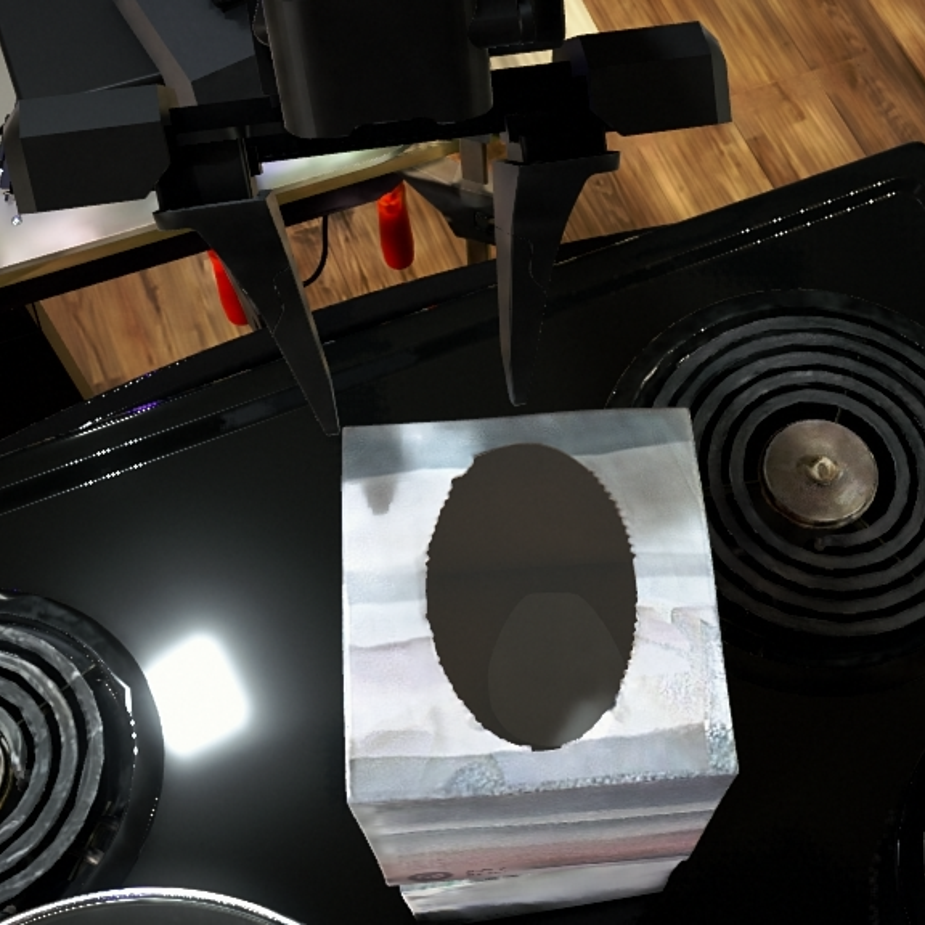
To pick up the tissue box at (594, 541), how wide is it across in centimeters? A rough figure will do. Answer: Probably around 11 cm.
How far away from the viewer does the tissue box at (594, 541) sit in centimeters? A rough figure will do. Answer: It's 41 cm away.
